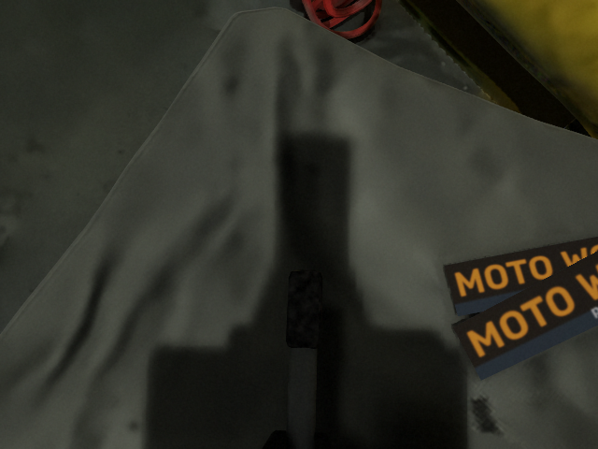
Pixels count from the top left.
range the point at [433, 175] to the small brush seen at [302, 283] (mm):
78
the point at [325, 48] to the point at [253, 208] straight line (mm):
72
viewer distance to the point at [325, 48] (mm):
163
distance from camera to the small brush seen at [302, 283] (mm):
104
